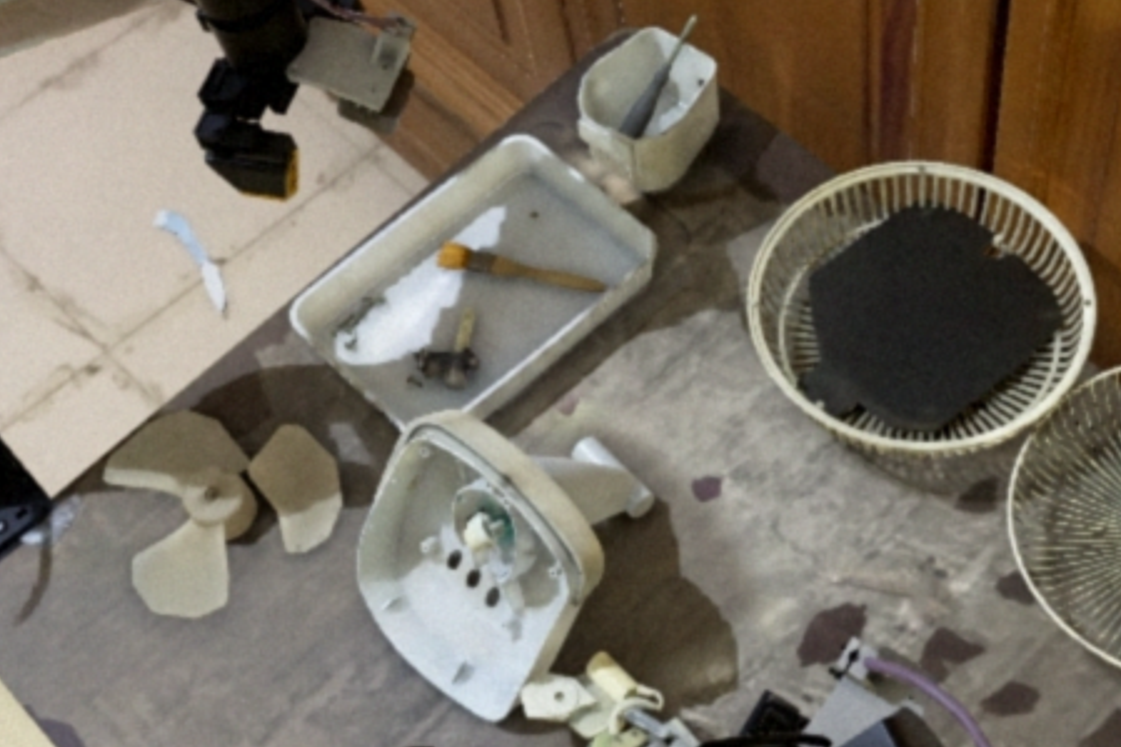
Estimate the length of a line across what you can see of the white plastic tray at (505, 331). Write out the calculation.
Real span ≈ 24.2 cm
Edges: (354, 387), (601, 190)
Span in the image = √((601 − 354)² + (387 − 190)²) = 316 px
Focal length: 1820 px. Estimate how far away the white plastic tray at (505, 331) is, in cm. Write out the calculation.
Distance from the camera = focal length × real span / span in the image = 1820 × 24.2 / 316 = 139.4 cm
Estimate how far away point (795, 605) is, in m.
1.26
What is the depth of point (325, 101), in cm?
260.0
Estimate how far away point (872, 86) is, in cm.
149.5
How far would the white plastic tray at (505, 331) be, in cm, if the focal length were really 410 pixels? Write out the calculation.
Distance from the camera = focal length × real span / span in the image = 410 × 24.2 / 316 = 31.4 cm
